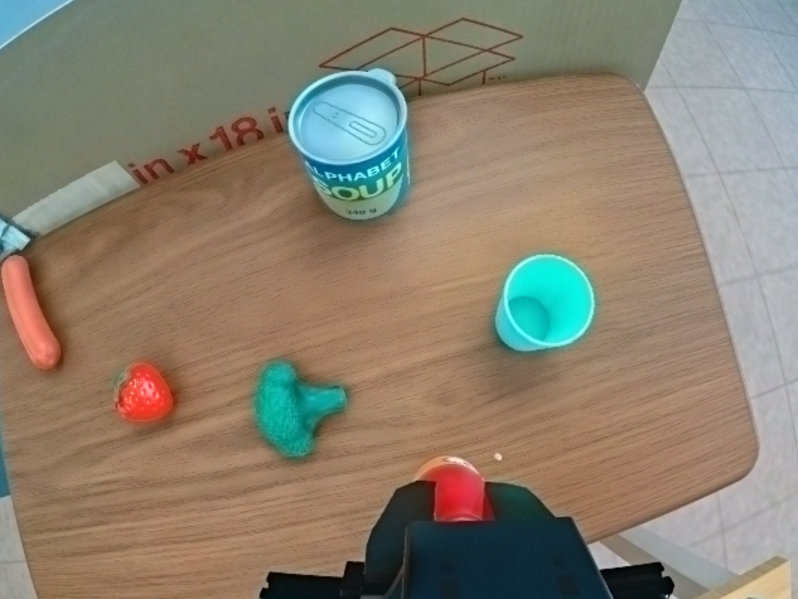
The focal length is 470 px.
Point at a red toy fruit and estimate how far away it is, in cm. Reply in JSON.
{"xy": [136, 390], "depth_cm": 25.4}
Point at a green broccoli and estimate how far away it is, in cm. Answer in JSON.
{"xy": [288, 409], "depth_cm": 26.5}
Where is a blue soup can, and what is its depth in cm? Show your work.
Position in the image: (390, 180)
Endpoints: (317, 191), (408, 167)
Size in the image = √((408 − 317)² + (191 − 167)²) = 94 px
True size ≈ 5.8 cm
Depth = focal length × true size / size in the image = 470 × 5.8 / 94 = 29.0 cm
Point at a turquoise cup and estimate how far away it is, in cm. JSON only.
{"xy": [554, 318], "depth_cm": 28.7}
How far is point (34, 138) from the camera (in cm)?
22.4
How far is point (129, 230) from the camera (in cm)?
30.5
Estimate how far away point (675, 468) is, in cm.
28.7
